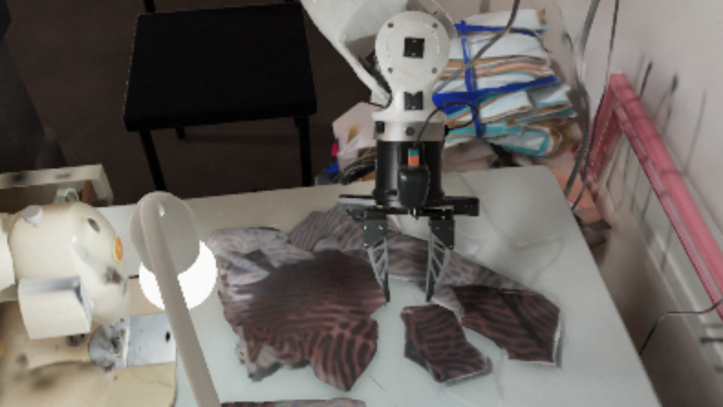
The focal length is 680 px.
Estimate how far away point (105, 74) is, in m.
2.285
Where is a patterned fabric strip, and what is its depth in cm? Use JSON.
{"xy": [531, 318], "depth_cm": 78.8}
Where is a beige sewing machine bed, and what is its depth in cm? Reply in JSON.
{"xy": [143, 330], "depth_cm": 78.4}
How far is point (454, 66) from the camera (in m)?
1.164
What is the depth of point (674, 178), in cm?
90.5
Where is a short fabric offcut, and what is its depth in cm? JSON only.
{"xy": [445, 347], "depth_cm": 76.5}
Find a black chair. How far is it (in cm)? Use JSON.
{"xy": [165, 74], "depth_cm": 155.8}
